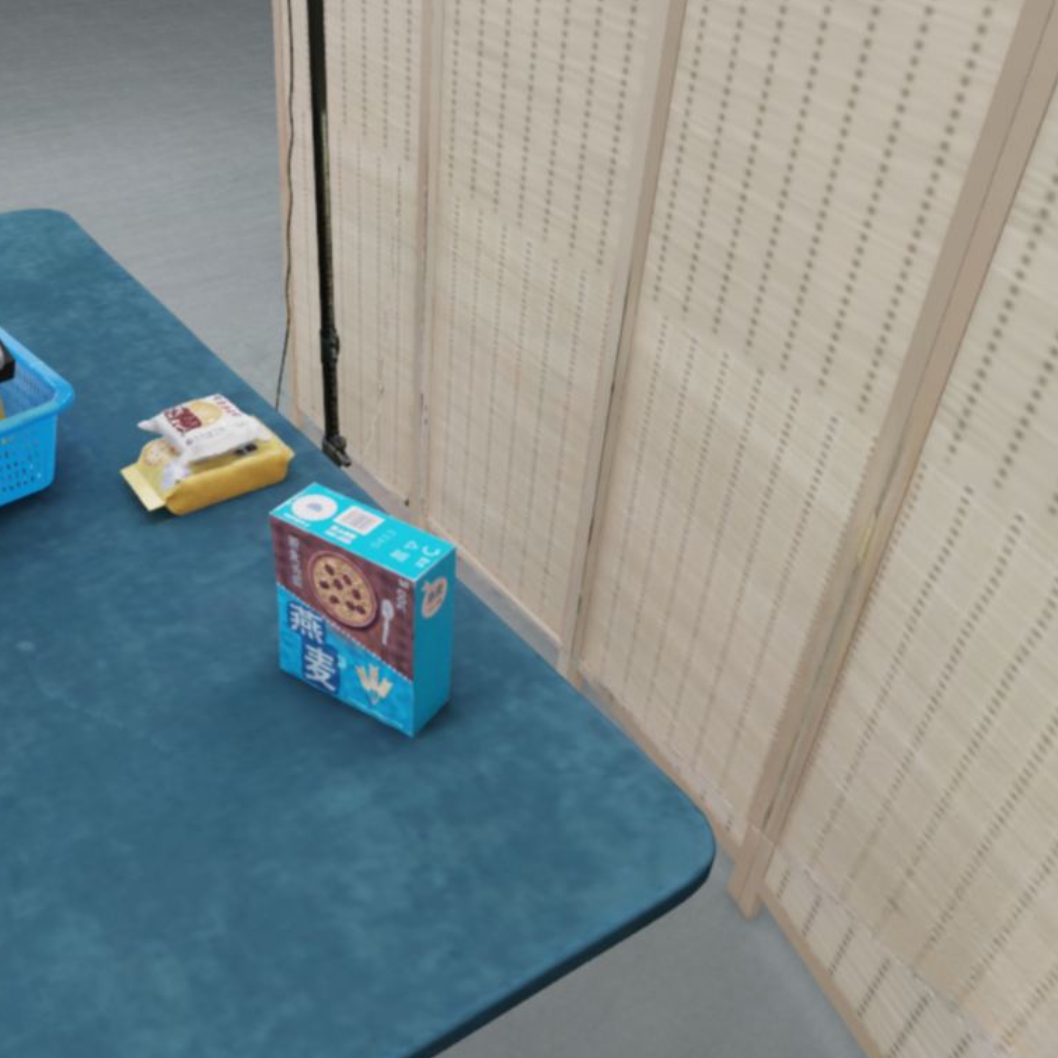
Tell which is farther away: the blue basket or the snack box.
blue basket

Would you mind estimating how wide the snack box is? (Unit: meters) Leave out the unit.
0.150

What is the direct line distance between the snack box at (x=377, y=564) and the white snack packet at (x=180, y=425)? (Unit: meters) Leave out the unit.
0.393

